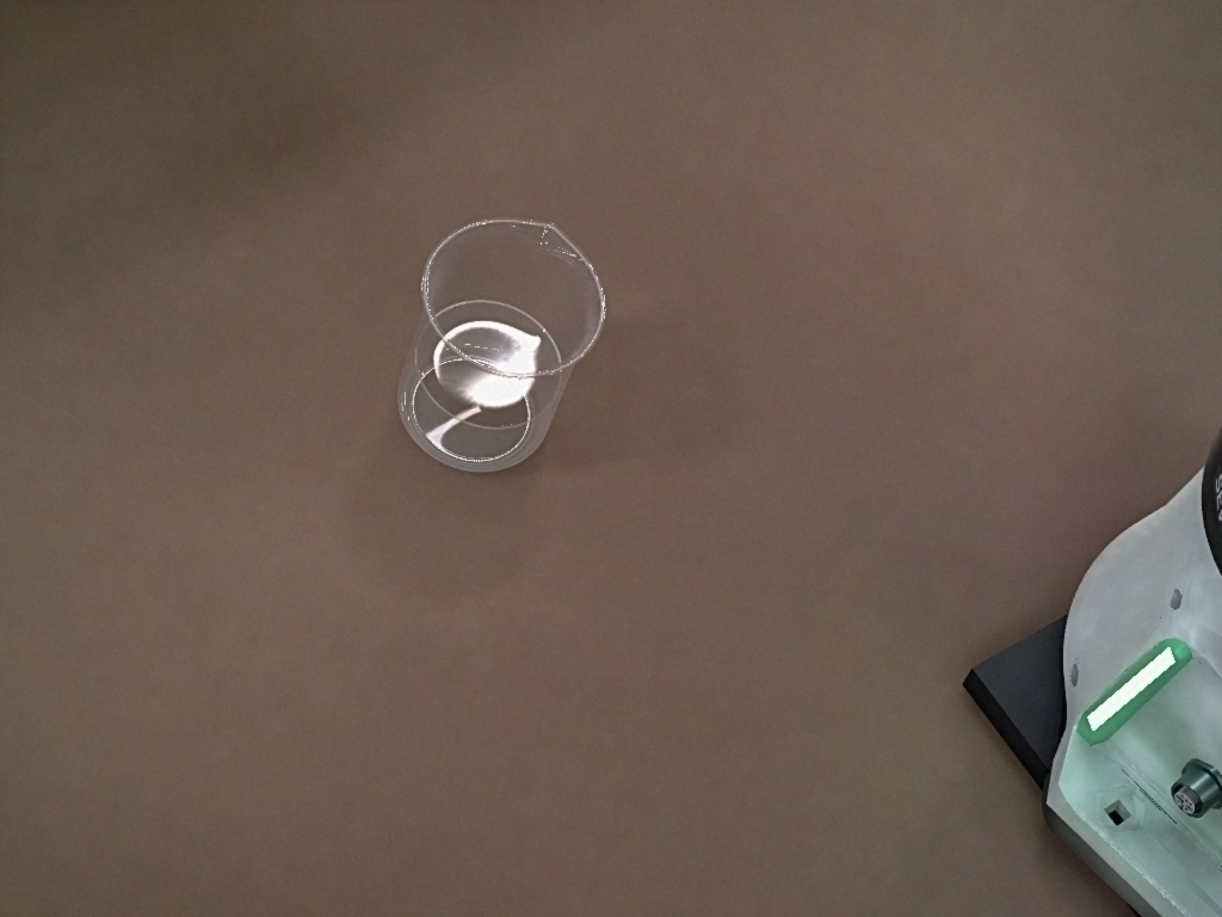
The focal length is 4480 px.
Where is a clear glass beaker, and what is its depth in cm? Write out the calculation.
Location: (499, 308)
Endpoints: (475, 471), (530, 219)
Size in pixels = sqrt((530 - 475)^2 + (471 - 219)^2) = 258 px
True size ≈ 8.6 cm
Distance from the camera = focal length * true size / size in pixels = 4480 * 8.6 / 258 = 149.3 cm
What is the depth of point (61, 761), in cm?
138.6
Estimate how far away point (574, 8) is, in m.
1.574
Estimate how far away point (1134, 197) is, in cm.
158.6
